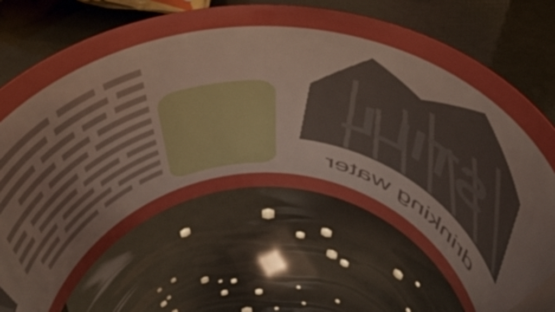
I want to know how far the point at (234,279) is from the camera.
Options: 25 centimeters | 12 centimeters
12 centimeters
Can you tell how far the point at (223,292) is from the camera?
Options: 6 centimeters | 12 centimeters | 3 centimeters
12 centimeters
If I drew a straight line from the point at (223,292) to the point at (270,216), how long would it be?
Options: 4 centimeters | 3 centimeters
3 centimeters
